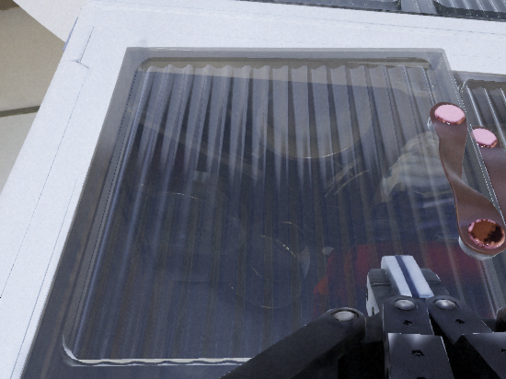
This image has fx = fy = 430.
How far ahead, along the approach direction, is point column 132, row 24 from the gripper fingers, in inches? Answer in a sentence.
Depth-wise, along the approach, point column 132, row 24 lies in front of the fingers by 5.8 in.

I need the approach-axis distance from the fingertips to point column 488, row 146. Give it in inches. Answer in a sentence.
The axial distance from the jaws to point column 488, row 146 is 3.5 in.

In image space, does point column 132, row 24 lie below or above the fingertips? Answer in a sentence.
Point column 132, row 24 appears above the fingertips in the picture.

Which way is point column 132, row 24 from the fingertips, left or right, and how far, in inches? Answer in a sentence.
I need to move sideways to line up with point column 132, row 24, and the move is 5.6 in to the left.

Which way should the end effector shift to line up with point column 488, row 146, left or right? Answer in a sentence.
Point column 488, row 146 is positioned to the gripper's right.

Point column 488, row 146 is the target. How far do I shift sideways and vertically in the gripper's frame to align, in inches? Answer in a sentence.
In the gripper frame, pointing the fingers straight at point column 488, row 146 calls for a shift of 2.7 in to the right and 1.6 in up.

